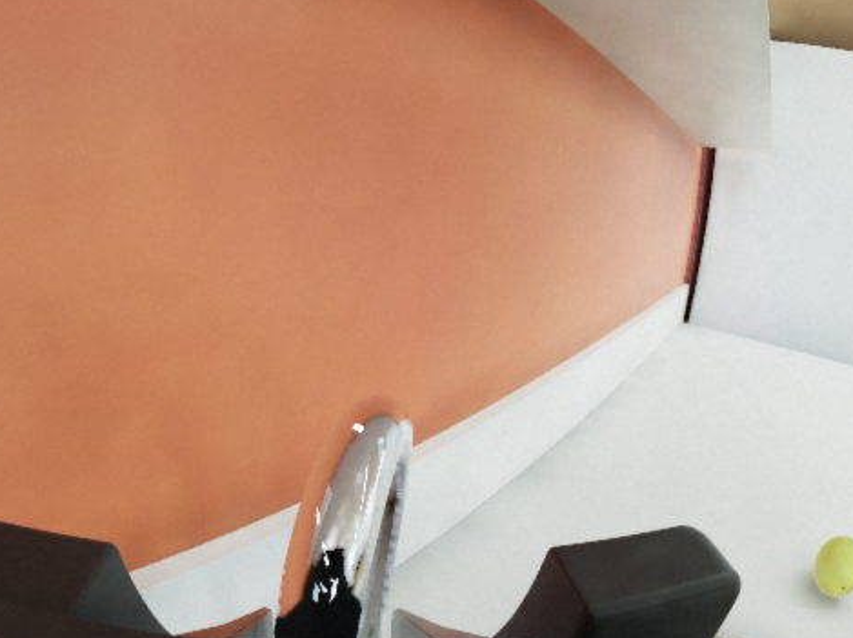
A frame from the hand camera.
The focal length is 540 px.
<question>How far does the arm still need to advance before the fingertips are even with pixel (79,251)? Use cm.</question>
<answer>9 cm</answer>
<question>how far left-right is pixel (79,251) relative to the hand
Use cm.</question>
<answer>10 cm left</answer>
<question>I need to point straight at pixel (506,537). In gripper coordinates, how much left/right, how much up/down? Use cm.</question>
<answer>15 cm right; 20 cm down</answer>
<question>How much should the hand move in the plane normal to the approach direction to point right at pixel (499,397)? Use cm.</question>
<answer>15 cm right; 10 cm down</answer>
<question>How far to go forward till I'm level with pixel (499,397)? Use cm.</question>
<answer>34 cm</answer>
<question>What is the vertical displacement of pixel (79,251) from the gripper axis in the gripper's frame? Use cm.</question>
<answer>9 cm up</answer>
